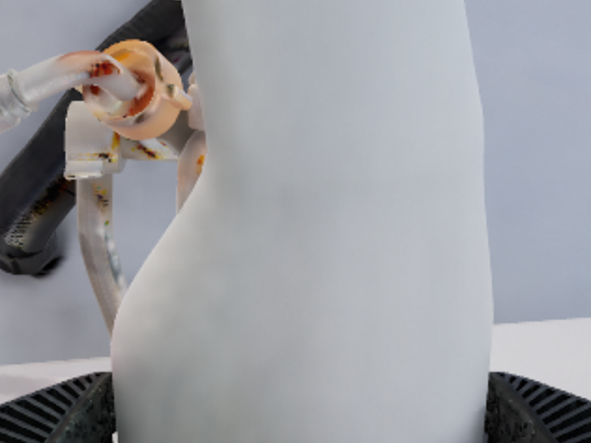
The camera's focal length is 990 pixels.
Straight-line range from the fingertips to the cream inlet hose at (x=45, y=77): eighteen centimetres.
